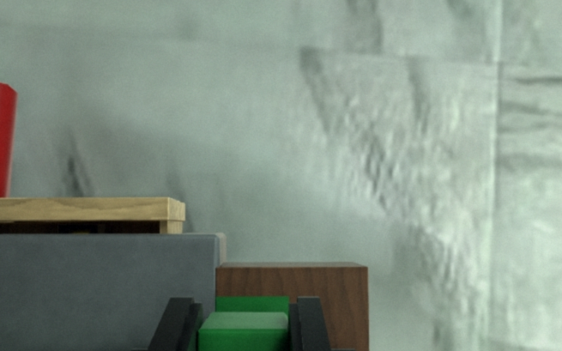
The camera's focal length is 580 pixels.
Work out which of the point at <317, 298> and the point at <527, 38> is closer to the camera. the point at <317, 298>
Is the camera more than 20 inches away from the point at <246, 149>? Answer yes or no. no
I'd like the distance from the camera to the point at <293, 254>. 10.1 inches
Please tell me the depth of the point at <496, 253> as seen from the camera. 10.3 inches
The point at <440, 87> is how far from the camera? 10.5 inches
